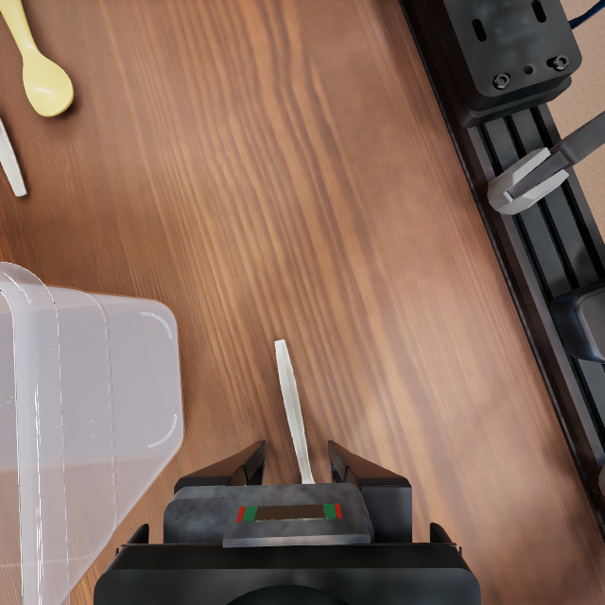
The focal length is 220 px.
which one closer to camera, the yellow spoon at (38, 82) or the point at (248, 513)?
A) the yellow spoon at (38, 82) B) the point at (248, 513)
B
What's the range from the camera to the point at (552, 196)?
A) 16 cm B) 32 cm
A
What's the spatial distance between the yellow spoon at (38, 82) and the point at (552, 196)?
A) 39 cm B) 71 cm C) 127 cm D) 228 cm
A
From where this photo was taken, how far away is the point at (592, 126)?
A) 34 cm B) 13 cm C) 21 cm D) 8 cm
B
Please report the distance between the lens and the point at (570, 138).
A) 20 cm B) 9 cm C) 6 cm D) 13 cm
D
